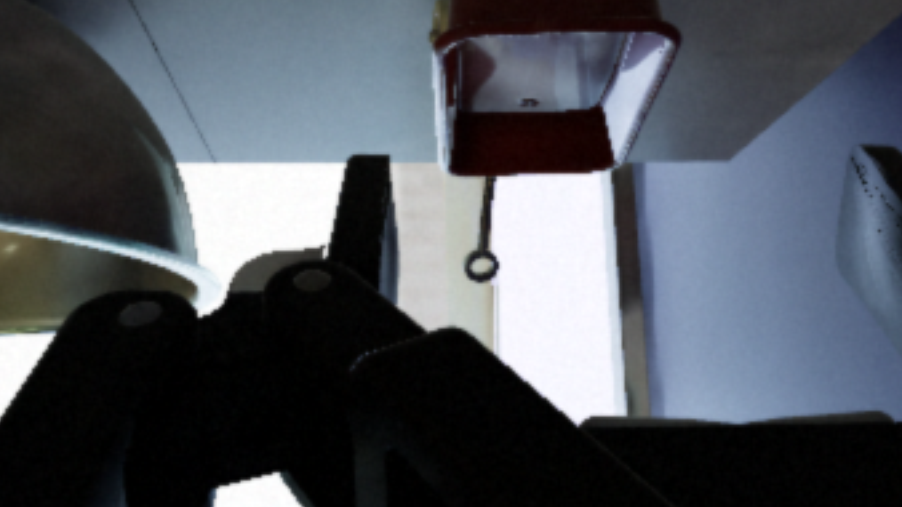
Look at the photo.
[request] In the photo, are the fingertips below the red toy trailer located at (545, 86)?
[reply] Yes.
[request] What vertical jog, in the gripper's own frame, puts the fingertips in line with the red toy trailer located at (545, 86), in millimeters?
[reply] 17 down
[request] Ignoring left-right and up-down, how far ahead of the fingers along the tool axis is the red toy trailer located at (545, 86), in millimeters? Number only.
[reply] 107
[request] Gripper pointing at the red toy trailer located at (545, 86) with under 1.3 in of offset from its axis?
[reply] Yes.
